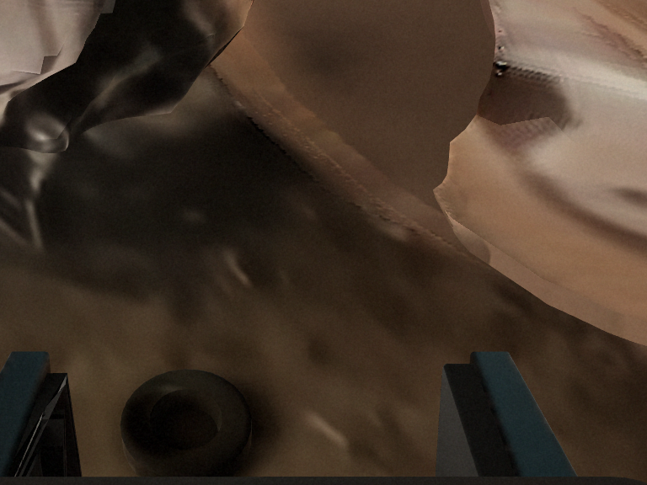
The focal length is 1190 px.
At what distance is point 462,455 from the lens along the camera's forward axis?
0.357 ft

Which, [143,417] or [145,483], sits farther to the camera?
[143,417]

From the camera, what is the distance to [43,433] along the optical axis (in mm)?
105

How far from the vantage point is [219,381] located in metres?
0.256

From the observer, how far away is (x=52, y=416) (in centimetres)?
10.8

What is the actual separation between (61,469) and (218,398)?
148 mm

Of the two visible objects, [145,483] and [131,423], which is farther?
[131,423]

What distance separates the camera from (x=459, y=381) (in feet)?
0.383

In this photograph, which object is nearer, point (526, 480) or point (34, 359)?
point (526, 480)

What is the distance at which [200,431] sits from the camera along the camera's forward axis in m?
0.252

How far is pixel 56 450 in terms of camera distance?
10.5 centimetres

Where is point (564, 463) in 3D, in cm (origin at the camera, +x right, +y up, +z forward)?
(2.0, -1.9, 10.2)

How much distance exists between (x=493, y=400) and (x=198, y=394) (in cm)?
14.9

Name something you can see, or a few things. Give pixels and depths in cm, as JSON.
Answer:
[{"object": "dark ring", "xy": [194, 429], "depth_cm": 25.2}]

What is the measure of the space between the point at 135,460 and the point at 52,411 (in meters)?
0.135

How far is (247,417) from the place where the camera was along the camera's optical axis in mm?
249

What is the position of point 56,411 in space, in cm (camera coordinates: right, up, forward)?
(-2.5, -1.6, 10.9)
